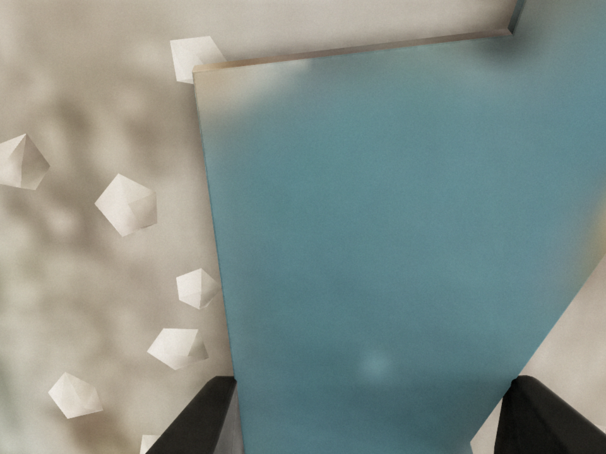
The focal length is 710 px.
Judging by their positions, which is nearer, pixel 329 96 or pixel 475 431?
pixel 329 96

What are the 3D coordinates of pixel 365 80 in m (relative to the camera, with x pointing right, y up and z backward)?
(0.005, 0.013, -0.060)

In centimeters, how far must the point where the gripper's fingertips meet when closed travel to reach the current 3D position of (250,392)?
1.5

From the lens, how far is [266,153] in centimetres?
6.4

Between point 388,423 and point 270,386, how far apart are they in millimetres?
15

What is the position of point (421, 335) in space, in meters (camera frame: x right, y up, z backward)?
(0.013, -0.011, -0.075)

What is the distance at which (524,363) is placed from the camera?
76mm

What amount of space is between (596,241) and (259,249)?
33mm

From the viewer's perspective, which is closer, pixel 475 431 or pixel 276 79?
pixel 276 79

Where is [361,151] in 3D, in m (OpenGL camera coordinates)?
(0.005, 0.007, -0.064)

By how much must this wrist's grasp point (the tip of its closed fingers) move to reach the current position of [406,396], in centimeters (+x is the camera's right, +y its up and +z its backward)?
(0.4, 0.3, 0.4)

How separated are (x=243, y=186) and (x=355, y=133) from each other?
1.2cm

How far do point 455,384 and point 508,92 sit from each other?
3.4 cm

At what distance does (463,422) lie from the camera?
81mm

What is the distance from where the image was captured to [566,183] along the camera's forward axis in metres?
0.065

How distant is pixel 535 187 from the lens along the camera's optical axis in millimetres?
65

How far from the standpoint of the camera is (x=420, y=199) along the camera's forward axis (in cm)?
6.6

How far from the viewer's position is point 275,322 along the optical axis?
74 mm

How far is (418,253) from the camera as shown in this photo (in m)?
0.069

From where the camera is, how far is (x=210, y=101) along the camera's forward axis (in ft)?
0.202
